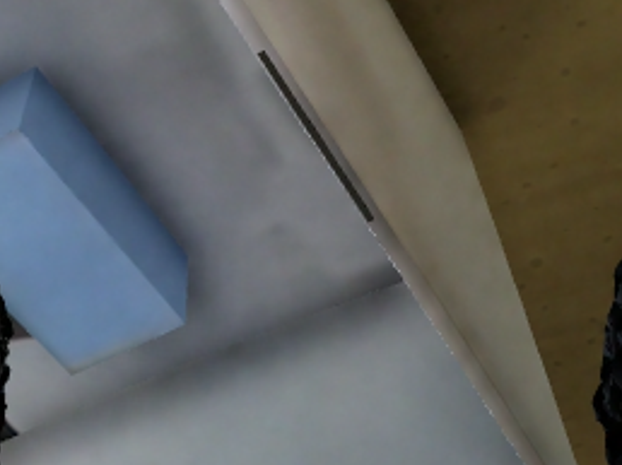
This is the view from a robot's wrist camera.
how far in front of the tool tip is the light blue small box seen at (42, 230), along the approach 8.4 centimetres.
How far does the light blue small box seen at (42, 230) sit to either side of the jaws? Left: 5.1 centimetres.
